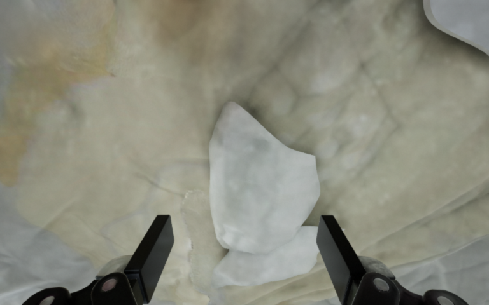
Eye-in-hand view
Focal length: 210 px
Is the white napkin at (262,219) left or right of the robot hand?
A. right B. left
A
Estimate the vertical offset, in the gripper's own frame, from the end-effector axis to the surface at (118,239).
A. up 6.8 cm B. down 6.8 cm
B
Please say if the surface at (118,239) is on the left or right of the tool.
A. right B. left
B
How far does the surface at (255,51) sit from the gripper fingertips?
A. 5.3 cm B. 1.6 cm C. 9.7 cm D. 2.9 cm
C
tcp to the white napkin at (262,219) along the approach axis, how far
0.8 cm
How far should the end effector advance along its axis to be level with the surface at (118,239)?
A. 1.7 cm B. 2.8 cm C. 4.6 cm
C
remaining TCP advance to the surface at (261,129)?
1.1 cm
